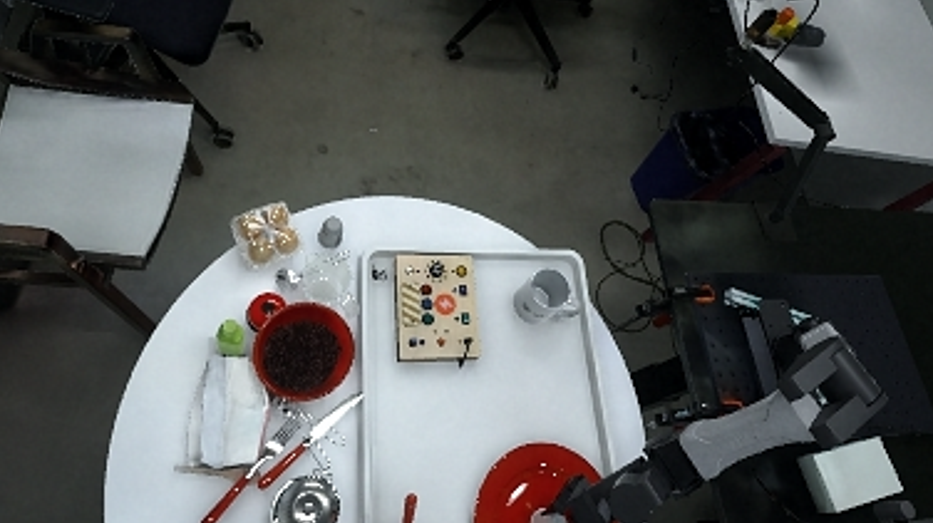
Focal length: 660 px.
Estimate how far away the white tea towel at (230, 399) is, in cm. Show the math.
Physical size ≈ 16.3 cm
Edge pixels: (224, 465), (235, 357)
Size in pixels = √((235 - 224)² + (465 - 357)²) = 109 px
Distance from the camera = focal length · physical size / size in pixels = 660 · 16.3 / 109 = 98.7 cm
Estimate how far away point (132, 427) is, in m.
1.022
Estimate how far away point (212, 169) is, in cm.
203.9
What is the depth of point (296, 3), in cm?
244.0
